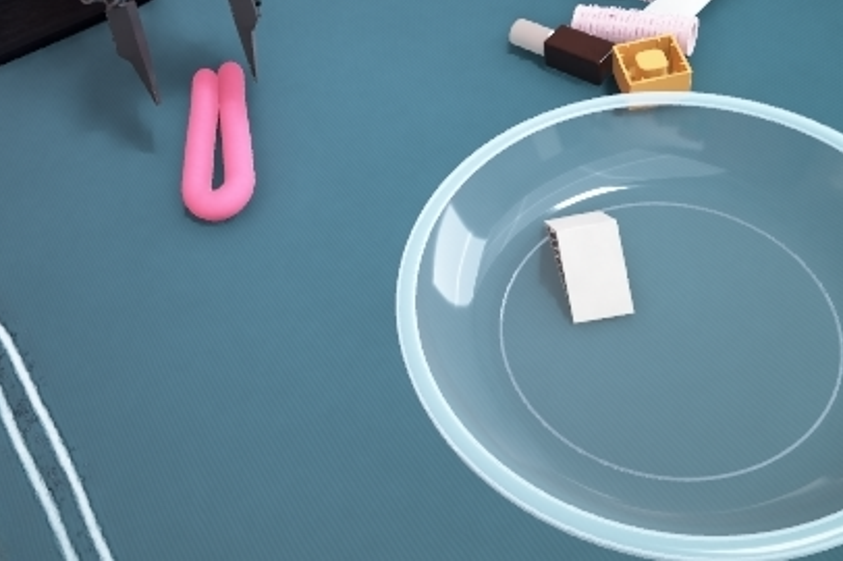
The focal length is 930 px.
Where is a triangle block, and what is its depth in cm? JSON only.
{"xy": [582, 258], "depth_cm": 42.5}
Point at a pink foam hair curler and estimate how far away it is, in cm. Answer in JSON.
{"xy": [200, 144], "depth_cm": 54.5}
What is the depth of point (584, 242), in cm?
42.4
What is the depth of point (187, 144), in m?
0.549
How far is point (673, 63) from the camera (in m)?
0.508
